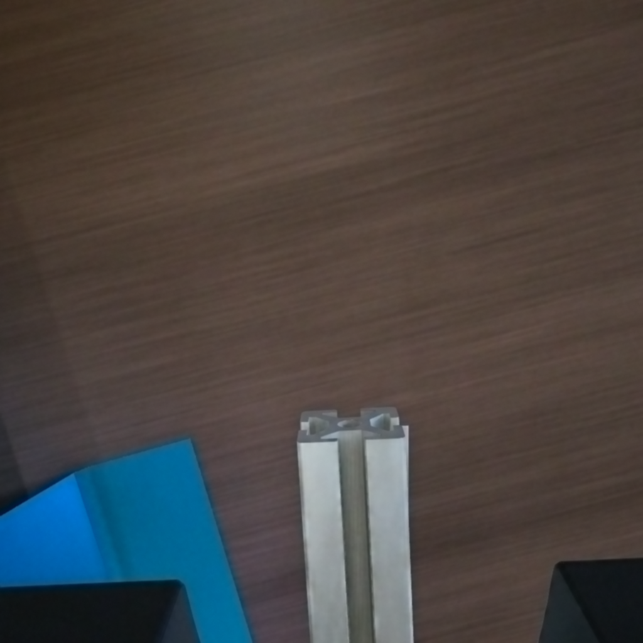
**Question:** Tell me how far it is between pixel (493, 502) and the silver metal bar at (372, 588).
A) 3.5 inches
B) 6.5 inches
**Answer:** A

**Question:** distance pixel (71, 59) and pixel (257, 469)
A) 5.1 inches
B) 3.3 inches
**Answer:** A

**Question:** In this image, is the silver metal bar at (372, 588) over 3 inches away from the camera?
A) Yes
B) No
**Answer:** A

**Question:** Can you tell how far pixel (257, 469) is from the camera?
A) 3.9 inches
B) 7.8 inches
**Answer:** B

**Question:** How long would a straight line from pixel (191, 549) to pixel (326, 345) be?
A) 2.9 inches
B) 1.5 inches
**Answer:** A

**Question:** Please tell me the depth of pixel (575, 292) as seen from the camera.
A) 13.4 inches
B) 4.4 inches
C) 2.5 inches
D) 7.7 inches
**Answer:** D

**Question:** What distance is there between pixel (575, 292) and pixel (365, 311)?
A) 1.5 inches
B) 2.5 inches
**Answer:** B

